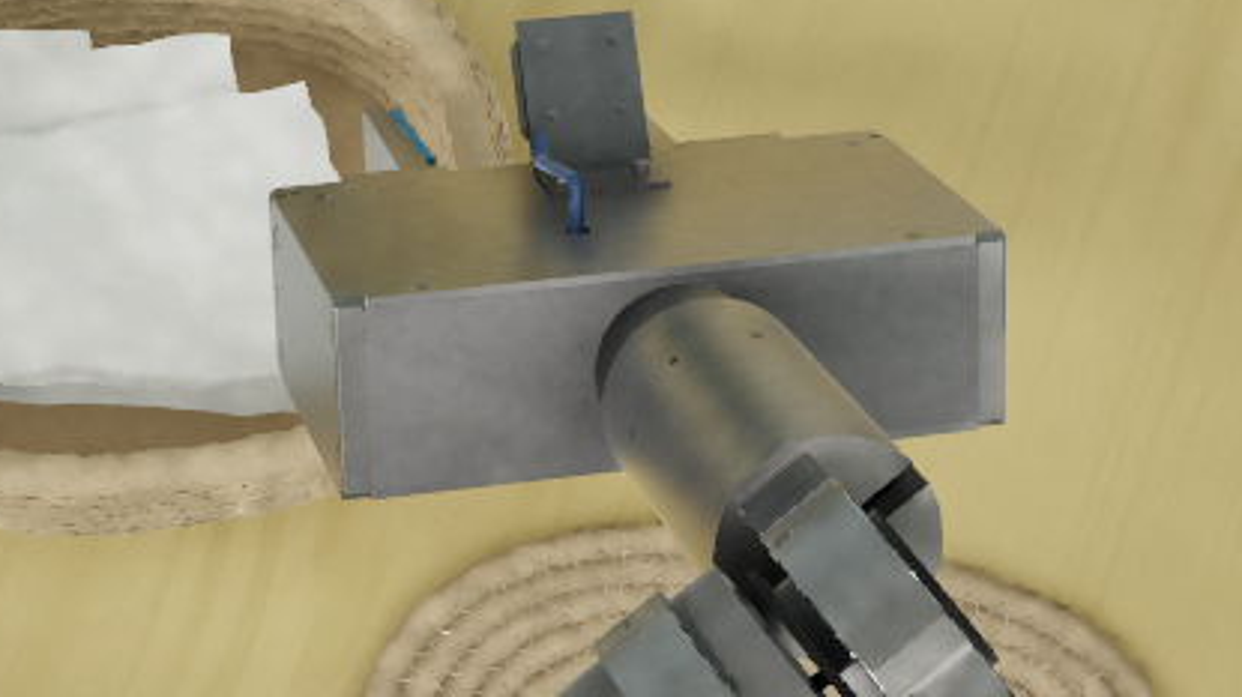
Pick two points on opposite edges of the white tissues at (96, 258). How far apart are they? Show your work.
Real size ~ 9.3 cm
Opposite edges: (92, 403), (104, 48)
Apparent size = sqrt((104 - 92)**2 + (403 - 48)**2) = 355 px
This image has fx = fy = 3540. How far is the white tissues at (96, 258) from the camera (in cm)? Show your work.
Depth = focal length * real size / apparent size = 3540 * 9.3 / 355 = 92.7 cm
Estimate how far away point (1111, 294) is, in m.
0.978
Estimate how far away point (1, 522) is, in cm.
91.3
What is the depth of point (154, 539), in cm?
96.5
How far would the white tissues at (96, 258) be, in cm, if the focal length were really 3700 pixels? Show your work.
Depth = focal length * real size / apparent size = 3700 * 9.3 / 355 = 96.9 cm
